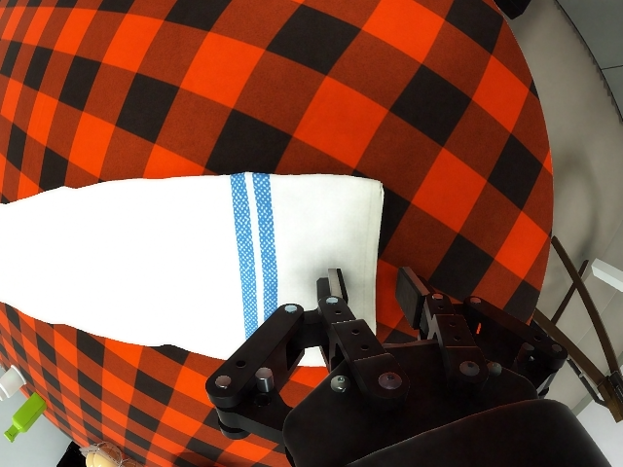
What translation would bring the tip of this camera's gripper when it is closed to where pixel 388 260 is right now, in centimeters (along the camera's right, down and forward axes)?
(1.3, -1.4, 0.1)

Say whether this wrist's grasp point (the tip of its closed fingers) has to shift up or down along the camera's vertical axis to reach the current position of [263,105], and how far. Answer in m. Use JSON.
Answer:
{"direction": "up", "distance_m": 0.104}

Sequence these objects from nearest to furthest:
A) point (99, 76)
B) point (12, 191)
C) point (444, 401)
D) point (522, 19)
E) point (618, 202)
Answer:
point (444, 401)
point (99, 76)
point (12, 191)
point (522, 19)
point (618, 202)

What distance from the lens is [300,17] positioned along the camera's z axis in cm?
12.9

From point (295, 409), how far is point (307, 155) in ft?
0.417

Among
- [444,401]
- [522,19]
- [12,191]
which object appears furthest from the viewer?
[522,19]

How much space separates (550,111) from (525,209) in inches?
46.61

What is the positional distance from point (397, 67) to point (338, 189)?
83mm

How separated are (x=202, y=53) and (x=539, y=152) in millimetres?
238

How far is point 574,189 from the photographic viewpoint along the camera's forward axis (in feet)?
2.841

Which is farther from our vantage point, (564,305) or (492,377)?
(564,305)

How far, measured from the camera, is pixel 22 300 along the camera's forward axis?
0.623 ft

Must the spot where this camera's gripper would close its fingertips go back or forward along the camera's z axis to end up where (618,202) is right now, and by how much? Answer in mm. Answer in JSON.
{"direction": "forward", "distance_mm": 700}

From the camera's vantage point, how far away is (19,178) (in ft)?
0.511

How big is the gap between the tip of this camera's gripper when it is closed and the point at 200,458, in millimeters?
324

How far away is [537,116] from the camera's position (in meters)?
0.138

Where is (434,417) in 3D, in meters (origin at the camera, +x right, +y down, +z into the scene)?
(0.034, 0.050, 0.058)

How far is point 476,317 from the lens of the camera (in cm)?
10.7

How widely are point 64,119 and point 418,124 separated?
26.1 centimetres

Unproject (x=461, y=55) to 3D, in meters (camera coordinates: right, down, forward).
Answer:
(0.095, -0.113, 0.131)

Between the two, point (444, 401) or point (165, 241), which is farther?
point (165, 241)

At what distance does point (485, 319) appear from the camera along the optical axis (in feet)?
0.334

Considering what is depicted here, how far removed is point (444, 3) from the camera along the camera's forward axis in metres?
0.121

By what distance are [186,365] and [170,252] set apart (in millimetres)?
105

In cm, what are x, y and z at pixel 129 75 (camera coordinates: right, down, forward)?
(-12.4, -10.8, 13.7)

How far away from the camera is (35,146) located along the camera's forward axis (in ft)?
0.486

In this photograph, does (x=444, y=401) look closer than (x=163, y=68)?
Yes
